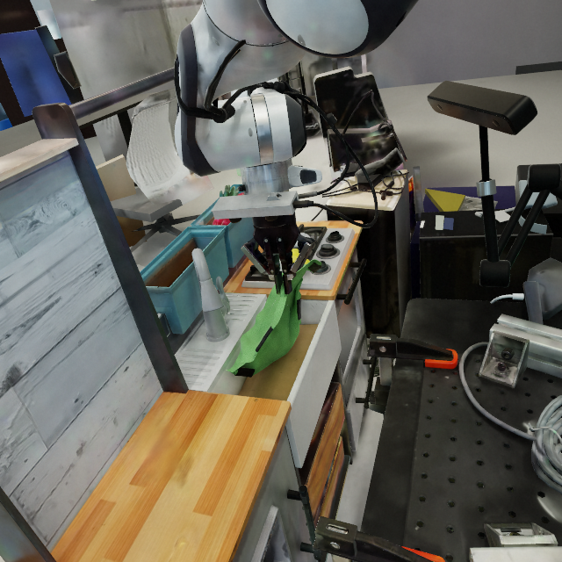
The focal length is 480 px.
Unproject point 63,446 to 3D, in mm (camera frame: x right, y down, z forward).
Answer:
(-302, 230, 675)

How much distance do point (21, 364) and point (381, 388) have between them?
18.29 inches

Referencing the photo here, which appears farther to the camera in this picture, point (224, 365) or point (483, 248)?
point (483, 248)

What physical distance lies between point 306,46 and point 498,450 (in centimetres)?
41.3

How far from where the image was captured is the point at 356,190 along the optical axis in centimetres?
166.1

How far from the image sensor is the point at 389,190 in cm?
158.5

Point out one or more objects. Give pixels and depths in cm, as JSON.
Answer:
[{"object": "grey cable", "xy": [464, 380], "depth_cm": 56.1}, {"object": "green towel", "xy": [272, 346], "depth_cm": 103.0}, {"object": "grey faucet", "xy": [208, 290], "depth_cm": 85.7}]

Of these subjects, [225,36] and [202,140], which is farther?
[202,140]

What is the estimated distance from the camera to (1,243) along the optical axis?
579mm

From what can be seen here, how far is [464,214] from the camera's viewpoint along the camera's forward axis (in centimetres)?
160.4

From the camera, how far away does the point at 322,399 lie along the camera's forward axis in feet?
3.33

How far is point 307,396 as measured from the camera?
36.01 inches

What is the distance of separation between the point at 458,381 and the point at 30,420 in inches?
21.20

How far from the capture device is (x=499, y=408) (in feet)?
1.73

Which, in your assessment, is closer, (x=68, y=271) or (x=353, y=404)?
(x=68, y=271)

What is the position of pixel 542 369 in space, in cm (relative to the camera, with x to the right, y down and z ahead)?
(30.1, 10.2, 55.9)

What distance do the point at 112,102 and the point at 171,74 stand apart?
0.621 feet

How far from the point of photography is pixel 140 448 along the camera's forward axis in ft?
2.57
